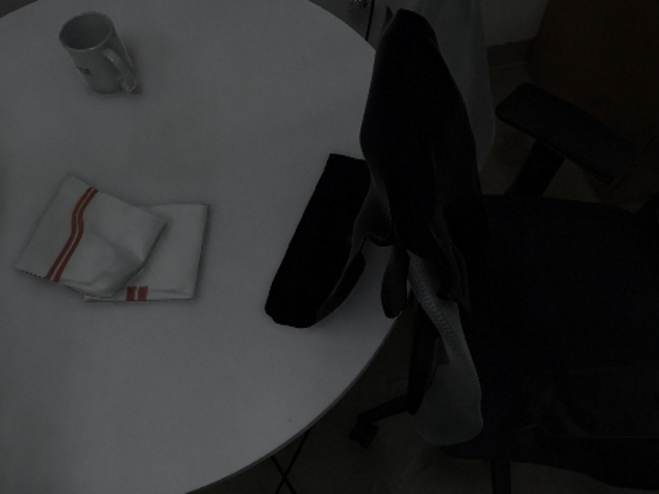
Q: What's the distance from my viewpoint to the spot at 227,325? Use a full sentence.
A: The estimated depth of the spot at 227,325 from the camera is 0.745 metres.
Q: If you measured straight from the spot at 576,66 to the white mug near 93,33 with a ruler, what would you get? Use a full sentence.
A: The actual distance between the spot at 576,66 and the white mug near 93,33 is close to 1.252 metres.
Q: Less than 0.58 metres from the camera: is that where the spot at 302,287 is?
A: no
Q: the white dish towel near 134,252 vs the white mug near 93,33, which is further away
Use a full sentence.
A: Seen from the camera, of the white dish towel near 134,252 and the white mug near 93,33 the further one is the white mug.
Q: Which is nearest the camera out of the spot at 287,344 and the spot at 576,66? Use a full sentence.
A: From the camera's viewpoint, the closer of the spot at 287,344 and the spot at 576,66 is the spot at 287,344.
